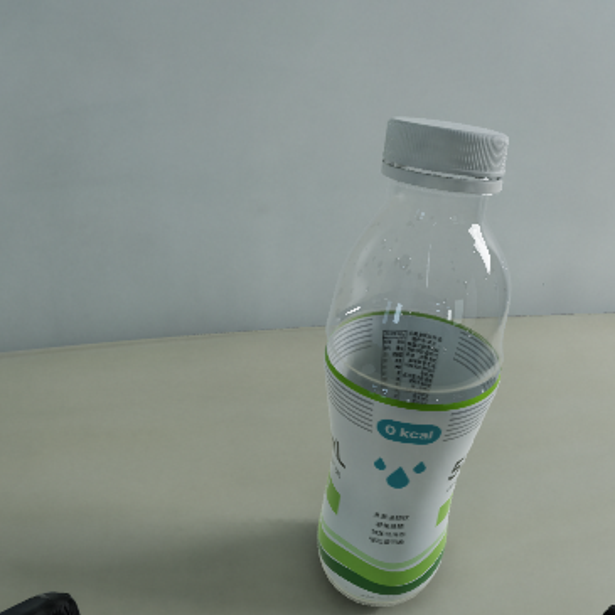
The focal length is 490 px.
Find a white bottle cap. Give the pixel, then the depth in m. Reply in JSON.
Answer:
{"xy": [475, 160], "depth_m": 0.133}

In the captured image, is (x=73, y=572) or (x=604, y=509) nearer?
(x=73, y=572)

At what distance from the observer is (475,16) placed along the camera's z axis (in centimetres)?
38.2

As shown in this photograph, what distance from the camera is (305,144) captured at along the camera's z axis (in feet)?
1.364

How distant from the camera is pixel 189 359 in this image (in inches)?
17.16

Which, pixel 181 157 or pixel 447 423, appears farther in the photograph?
pixel 181 157

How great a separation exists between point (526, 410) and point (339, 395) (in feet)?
0.902

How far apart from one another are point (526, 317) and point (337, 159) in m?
0.297

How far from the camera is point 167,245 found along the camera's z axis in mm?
432

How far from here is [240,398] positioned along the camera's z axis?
38.6 cm

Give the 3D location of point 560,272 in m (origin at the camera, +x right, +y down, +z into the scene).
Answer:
(0.298, -0.048, 0.527)

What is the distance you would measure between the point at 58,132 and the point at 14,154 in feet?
0.148

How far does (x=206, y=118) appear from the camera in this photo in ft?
1.279

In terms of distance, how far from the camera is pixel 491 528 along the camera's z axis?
0.874ft

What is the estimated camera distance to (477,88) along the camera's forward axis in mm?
415

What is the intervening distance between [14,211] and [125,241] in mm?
111

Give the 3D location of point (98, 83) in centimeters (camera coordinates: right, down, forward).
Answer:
(-17.7, -18.8, 35.7)

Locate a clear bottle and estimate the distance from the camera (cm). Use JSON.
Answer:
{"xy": [383, 406], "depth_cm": 15.7}

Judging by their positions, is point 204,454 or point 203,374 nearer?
point 204,454
